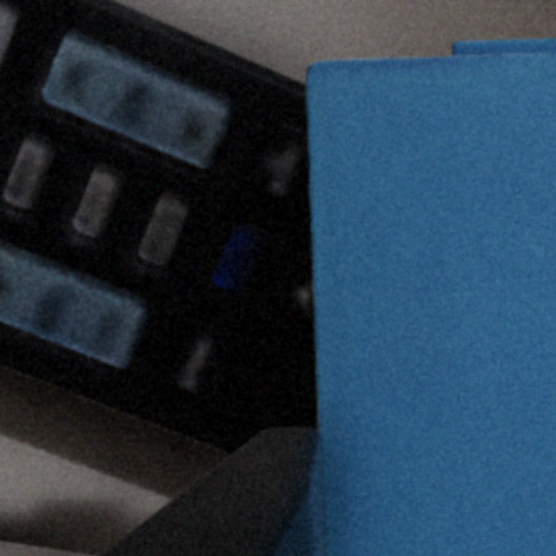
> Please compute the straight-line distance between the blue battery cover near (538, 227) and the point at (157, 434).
From the blue battery cover near (538, 227) to the point at (157, 434) it is 117 mm.
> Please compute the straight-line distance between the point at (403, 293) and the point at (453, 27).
From the point at (403, 293) to the point at (453, 27) it is 112 mm.
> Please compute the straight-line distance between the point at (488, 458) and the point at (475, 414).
From the point at (488, 458) to the point at (475, 414) it is 3 mm.
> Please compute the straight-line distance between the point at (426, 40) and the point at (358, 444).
From the point at (426, 40) to the point at (358, 444) it is 114 mm.
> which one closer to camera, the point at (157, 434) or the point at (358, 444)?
Comparing the point at (157, 434) with the point at (358, 444), the nearer to the camera is the point at (358, 444).
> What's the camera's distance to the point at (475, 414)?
The z-distance from the camera to the point at (475, 414) is 112 mm.
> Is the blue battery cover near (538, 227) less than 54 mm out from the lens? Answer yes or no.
no
